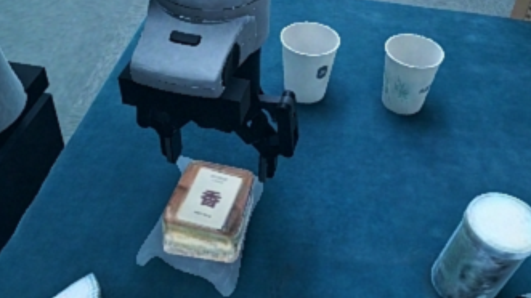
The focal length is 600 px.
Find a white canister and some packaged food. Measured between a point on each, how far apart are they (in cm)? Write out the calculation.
White canister: pixel (456, 273), depth ~ 53.9 cm
Packaged food: pixel (201, 234), depth ~ 55.7 cm
Offset across the image ~ 23.7 cm
Depth offset = 55.7 - 53.9 = 1.8 cm
Total distance = sqrt(offset across the image**2 + depth offset**2) = sqrt(23.7**2 + 1.8**2) = 23.8 cm
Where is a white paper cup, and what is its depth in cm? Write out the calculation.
Location: (316, 58)
Opposite edges: (310, 22), (310, 102)
Size in the image = 102 - 22 = 80 px
Actual size ~ 10.0 cm
Depth = focal length * actual size / size in the image = 600 * 10.0 / 80 = 75.0 cm
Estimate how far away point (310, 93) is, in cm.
74.4
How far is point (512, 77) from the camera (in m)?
0.85
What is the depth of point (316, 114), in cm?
74.3
